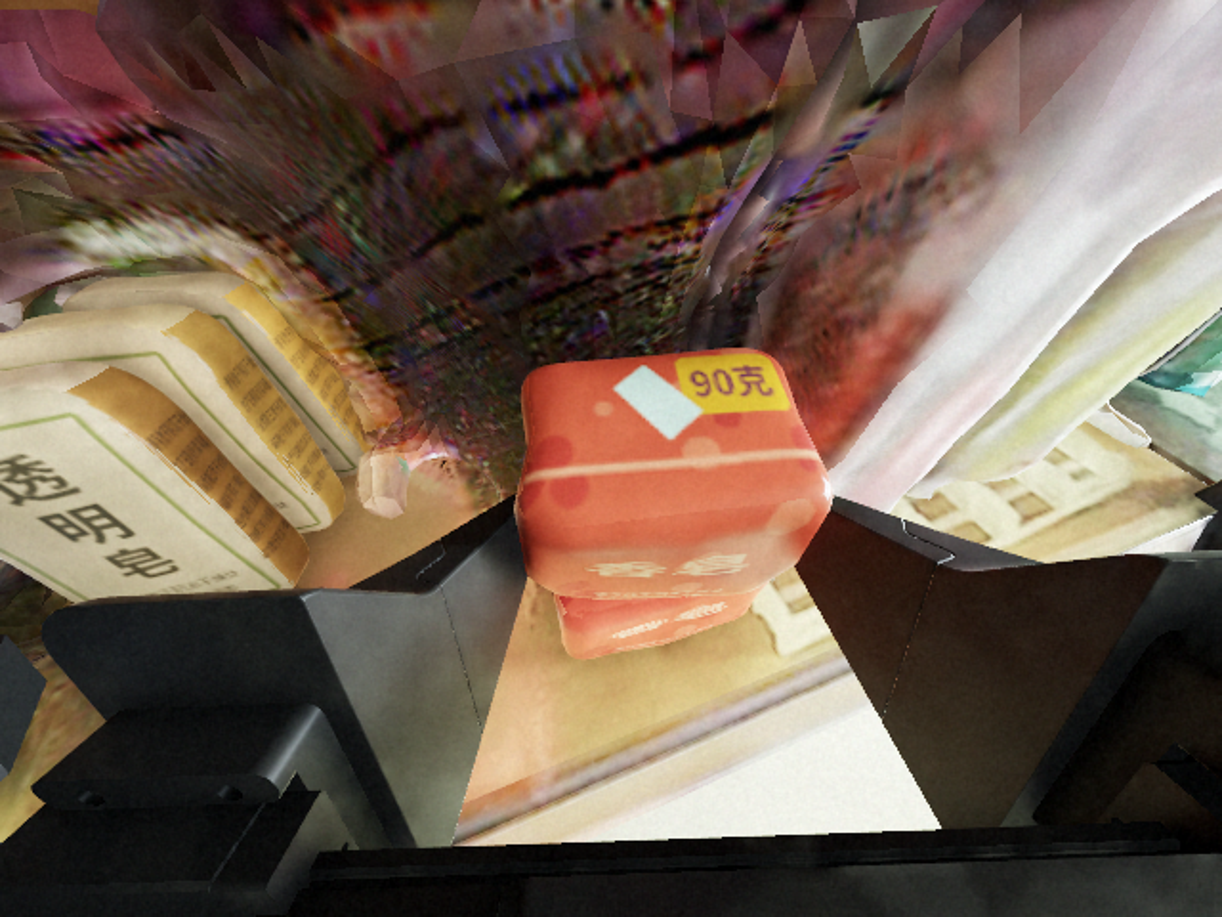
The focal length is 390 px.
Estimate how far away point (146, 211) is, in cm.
13.3
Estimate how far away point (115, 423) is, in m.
0.125
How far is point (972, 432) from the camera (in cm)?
17.1
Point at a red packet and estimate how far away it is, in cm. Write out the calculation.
Pixel: (642, 432)
Endpoints: (517, 490), (822, 463)
Size in the image = √((822 - 517)² + (490 - 463)²) = 306 px
Actual size ≈ 6.1 cm
Distance from the camera = focal length · actual size / size in the image = 390 · 6.1 / 306 = 7.8 cm
